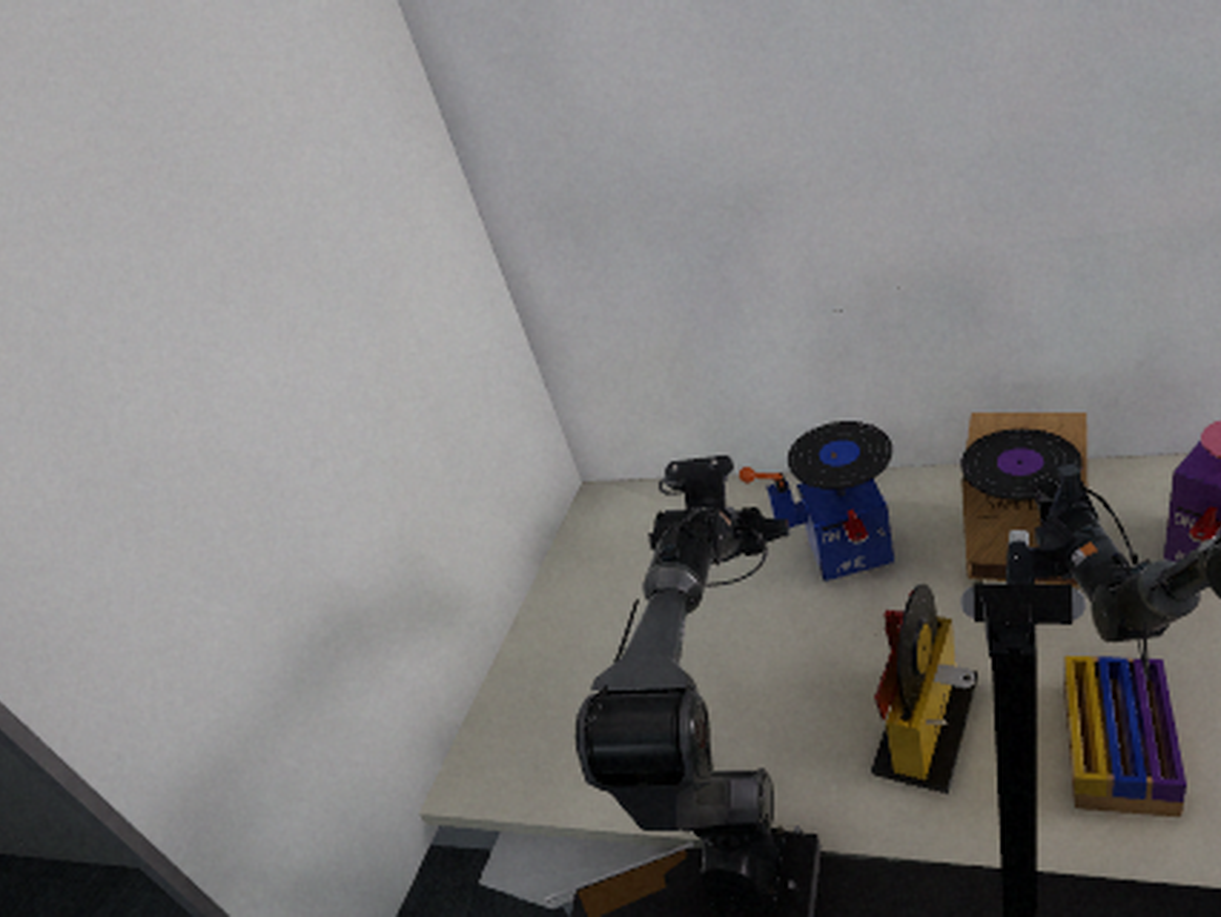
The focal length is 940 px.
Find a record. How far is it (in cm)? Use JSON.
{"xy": [981, 468], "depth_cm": 123.6}
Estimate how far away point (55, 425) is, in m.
0.792
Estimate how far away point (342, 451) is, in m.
1.129
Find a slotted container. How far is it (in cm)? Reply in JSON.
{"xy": [1122, 740], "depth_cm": 110.0}
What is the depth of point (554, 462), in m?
1.649
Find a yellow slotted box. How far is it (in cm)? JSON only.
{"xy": [941, 706], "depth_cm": 115.7}
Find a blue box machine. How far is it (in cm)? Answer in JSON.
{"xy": [846, 537], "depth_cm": 136.5}
